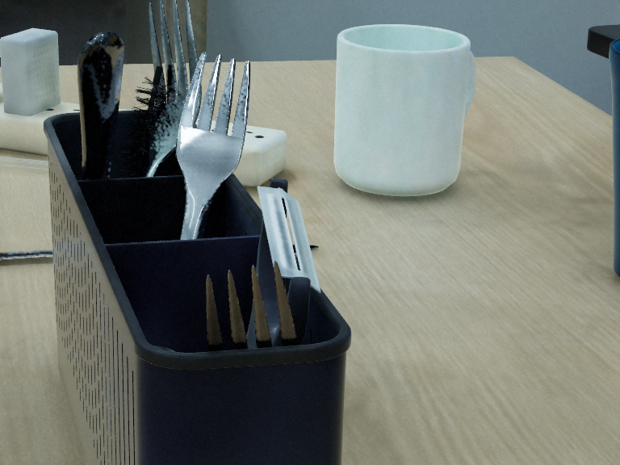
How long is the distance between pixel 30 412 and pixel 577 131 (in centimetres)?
55.8

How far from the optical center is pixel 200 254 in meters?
0.51

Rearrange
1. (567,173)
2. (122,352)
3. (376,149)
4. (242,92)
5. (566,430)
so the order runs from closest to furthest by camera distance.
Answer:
1. (122,352)
2. (242,92)
3. (566,430)
4. (376,149)
5. (567,173)

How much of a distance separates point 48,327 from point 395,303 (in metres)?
0.17

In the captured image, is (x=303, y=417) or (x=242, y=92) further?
(x=242, y=92)

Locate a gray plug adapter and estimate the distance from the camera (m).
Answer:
(22,83), 0.978 m

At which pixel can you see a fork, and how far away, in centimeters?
(207,156), 57.6 centimeters

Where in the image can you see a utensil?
(102, 111)

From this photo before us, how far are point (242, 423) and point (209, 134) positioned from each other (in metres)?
0.17

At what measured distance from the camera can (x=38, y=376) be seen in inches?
26.57

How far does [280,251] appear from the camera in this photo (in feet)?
1.51

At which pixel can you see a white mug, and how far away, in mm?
(426,103), 909 mm

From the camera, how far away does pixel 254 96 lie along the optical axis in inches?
45.26

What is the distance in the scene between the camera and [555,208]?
926 mm

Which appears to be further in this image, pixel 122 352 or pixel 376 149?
pixel 376 149

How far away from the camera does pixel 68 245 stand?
1.939 feet

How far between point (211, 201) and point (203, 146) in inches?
0.81

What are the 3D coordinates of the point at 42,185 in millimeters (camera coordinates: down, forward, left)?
(-28, 930, 157)

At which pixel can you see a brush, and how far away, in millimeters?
(147,130), 658 millimeters

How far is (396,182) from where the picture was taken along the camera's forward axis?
3.027ft

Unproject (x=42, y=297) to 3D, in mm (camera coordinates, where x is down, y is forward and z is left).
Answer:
(31, 761, 129)

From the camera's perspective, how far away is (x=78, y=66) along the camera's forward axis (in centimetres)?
51.4
